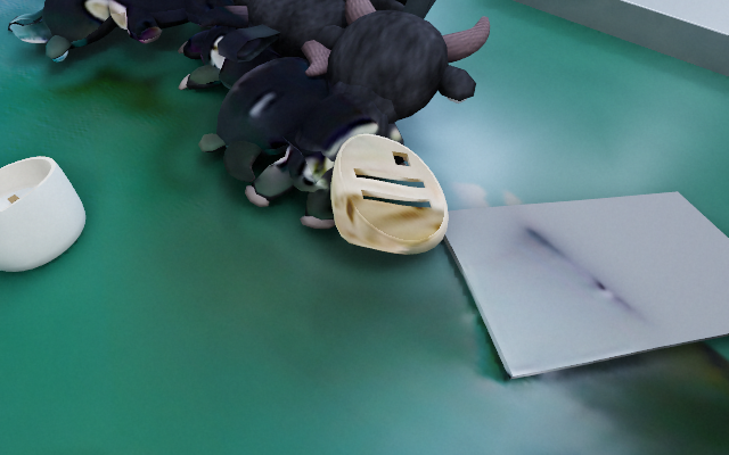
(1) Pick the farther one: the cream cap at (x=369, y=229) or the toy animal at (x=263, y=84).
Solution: The toy animal.
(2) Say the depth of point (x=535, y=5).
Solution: 0.370 m.
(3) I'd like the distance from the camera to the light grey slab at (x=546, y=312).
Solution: 0.196 m.
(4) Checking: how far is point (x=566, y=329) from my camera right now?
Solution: 0.192 m.
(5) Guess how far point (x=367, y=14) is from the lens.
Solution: 0.238 m.
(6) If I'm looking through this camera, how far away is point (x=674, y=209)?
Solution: 0.238 m.
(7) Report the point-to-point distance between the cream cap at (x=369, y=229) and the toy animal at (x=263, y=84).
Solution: 0.105 m.
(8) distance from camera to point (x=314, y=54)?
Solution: 0.241 m.
